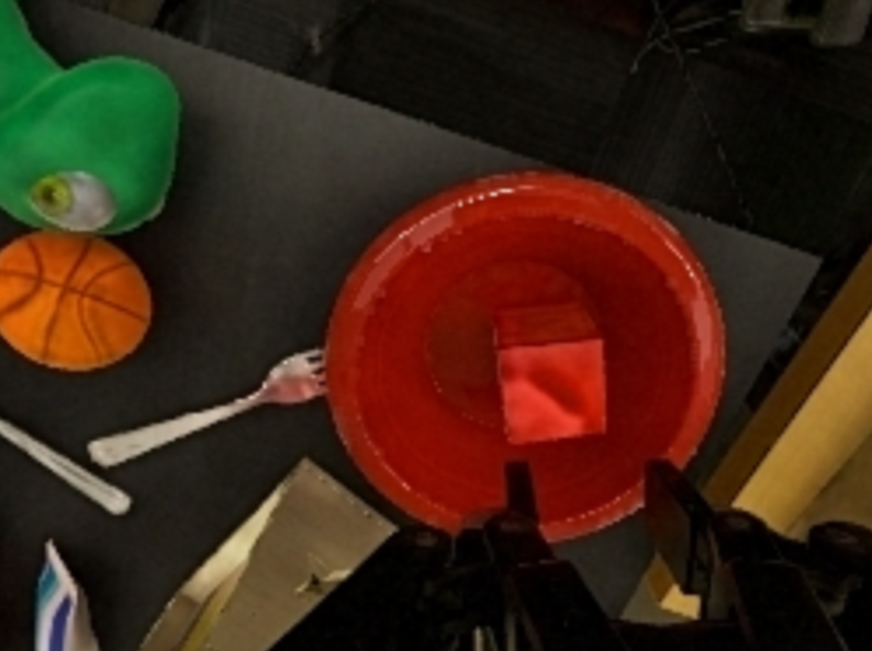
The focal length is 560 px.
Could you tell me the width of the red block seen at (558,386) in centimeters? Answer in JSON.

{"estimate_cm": 4.4}

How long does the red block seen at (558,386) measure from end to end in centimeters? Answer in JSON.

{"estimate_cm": 6.5}

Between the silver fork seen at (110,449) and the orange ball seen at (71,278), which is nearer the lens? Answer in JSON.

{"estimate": "orange ball"}

